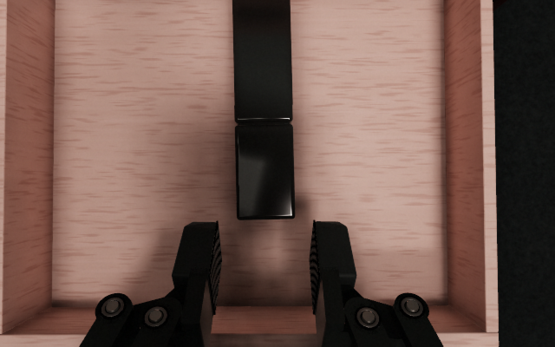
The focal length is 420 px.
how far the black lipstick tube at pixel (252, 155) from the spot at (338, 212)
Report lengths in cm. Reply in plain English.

Straight-line distance, the black lipstick tube at pixel (252, 155) to the spot at (338, 212): 4.2cm.

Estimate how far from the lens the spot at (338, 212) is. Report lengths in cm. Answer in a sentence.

The spot at (338, 212) lies at roughly 15.9cm from the camera.

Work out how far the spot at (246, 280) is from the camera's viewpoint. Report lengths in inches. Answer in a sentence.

The distance from the camera to the spot at (246, 280) is 6.2in.

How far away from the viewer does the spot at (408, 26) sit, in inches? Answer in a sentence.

From where the picture was taken, the spot at (408, 26) is about 6.3in away.

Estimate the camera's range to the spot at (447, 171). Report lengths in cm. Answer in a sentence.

In this image, the depth of the spot at (447, 171) is roughly 15.8cm.

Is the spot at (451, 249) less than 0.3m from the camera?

yep

